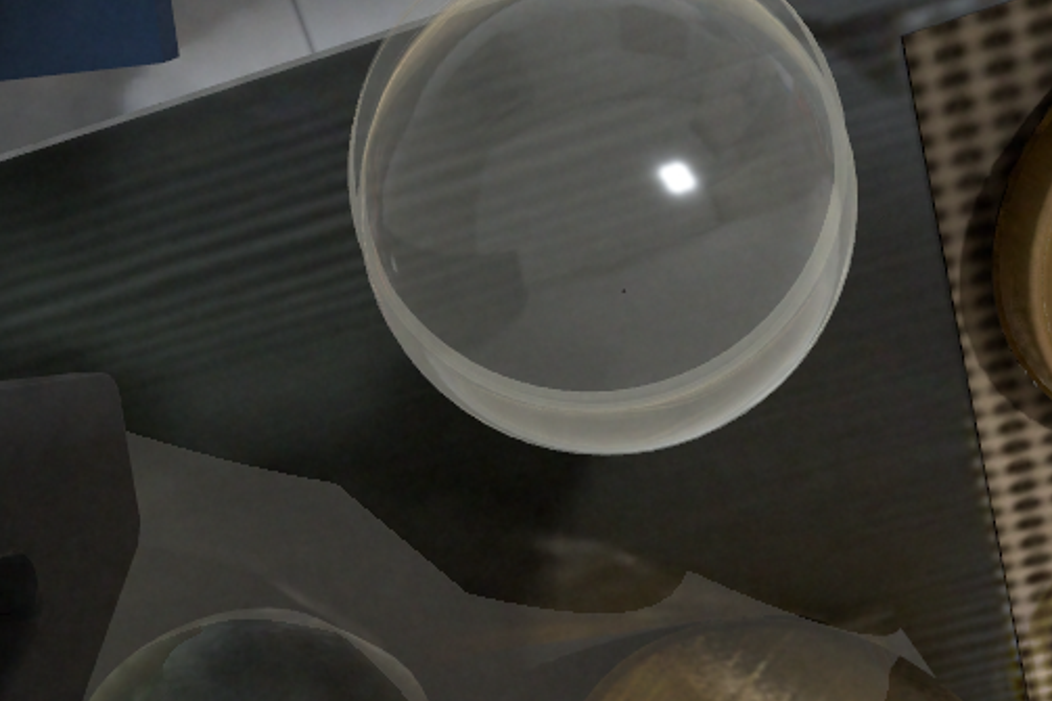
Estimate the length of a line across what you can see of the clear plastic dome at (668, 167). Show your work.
Physical size ≈ 5.4 cm
Edges: (360, 245), (844, 124)
Apparent size = √((844 − 360)² + (245 − 124)²) = 499 px
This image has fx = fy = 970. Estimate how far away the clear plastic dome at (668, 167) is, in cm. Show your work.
Distance = focal length × physical size ÷ apparent size = 970 × 5.4 ÷ 499 = 10.5 cm
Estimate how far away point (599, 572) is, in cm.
16.5
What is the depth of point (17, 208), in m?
0.141
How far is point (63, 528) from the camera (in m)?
0.064
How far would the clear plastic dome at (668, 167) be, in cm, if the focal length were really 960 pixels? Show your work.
Distance = focal length × physical size ÷ apparent size = 960 × 5.4 ÷ 499 = 10.4 cm
